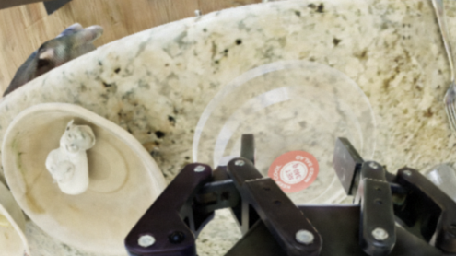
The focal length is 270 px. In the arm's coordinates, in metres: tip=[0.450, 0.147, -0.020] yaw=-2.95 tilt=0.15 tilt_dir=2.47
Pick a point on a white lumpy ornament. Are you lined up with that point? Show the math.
White lumpy ornament: pixel (73, 174)
Spot straight below the gripper: (273, 102)
Error right in the image ≈ -0.209 m
Error up in the image ≈ -0.060 m
Image right, in the arm's axes = (cos(yaw), sin(yaw)) = (cos(-2.95), sin(-2.95)) = (-0.982, -0.190)
Image up, in the arm's axes = (-sin(yaw), cos(yaw)) = (0.190, -0.982)
Move = error right × image right + error up × image up = -0.209 × (-0.982, -0.190) + (-0.060) × (0.190, -0.982) = (0.194, 0.099) m
New position = tip + move = (0.450, 0.147) + (0.194, 0.099) = (0.644, 0.246) m
Distance to move = √(0.194² + 0.099²) = 0.218 m
Lined up (within 0.02 m)? 0.218 ≥ 0.02, so no
